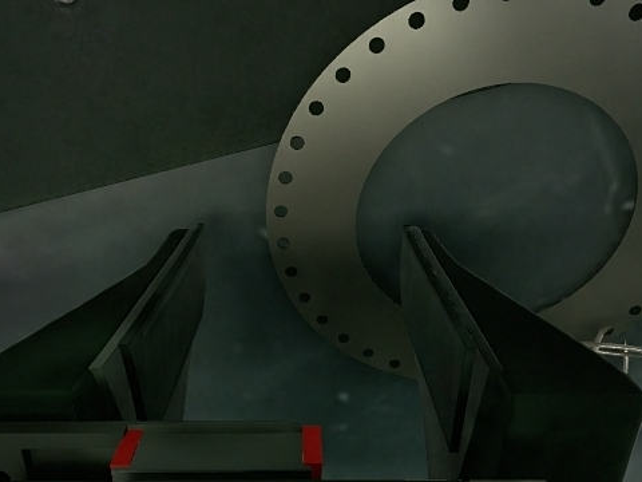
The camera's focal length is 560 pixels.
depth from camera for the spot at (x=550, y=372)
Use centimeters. 9.7 cm
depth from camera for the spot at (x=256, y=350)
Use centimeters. 20.5 cm
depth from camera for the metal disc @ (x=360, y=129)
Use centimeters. 15.7 cm
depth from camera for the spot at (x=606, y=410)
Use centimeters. 9.3 cm
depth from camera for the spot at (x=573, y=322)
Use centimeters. 19.6 cm
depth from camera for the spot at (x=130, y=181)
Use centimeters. 16.8 cm
